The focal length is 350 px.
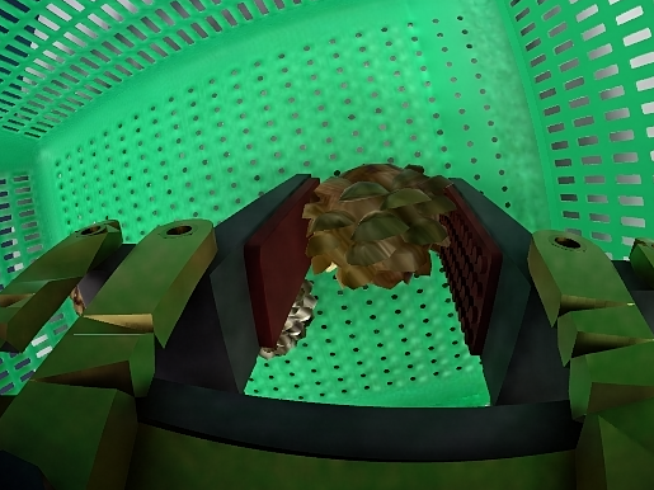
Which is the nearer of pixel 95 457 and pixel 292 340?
pixel 95 457

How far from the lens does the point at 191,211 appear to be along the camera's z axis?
0.160 metres

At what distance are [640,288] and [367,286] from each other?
126 mm

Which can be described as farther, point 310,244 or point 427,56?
point 427,56

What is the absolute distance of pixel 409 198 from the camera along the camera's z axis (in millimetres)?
73

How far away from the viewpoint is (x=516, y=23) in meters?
0.114

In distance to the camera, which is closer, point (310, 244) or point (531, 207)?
point (310, 244)

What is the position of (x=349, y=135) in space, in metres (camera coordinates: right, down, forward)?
(0.009, -0.047, 0.144)

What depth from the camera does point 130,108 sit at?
6.16 inches

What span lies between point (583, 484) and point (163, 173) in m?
0.182

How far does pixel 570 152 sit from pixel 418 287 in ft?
0.287

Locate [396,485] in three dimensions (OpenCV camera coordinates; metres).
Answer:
(0.004, 0.015, 0.018)

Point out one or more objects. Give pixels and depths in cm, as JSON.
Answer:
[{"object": "brown pine cone", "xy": [370, 235], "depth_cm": 7.3}]

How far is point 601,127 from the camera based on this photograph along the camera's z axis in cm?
9.0

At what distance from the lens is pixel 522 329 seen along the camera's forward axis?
42 mm

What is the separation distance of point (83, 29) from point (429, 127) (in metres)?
0.216

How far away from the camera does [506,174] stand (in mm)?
136

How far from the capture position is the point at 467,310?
61mm
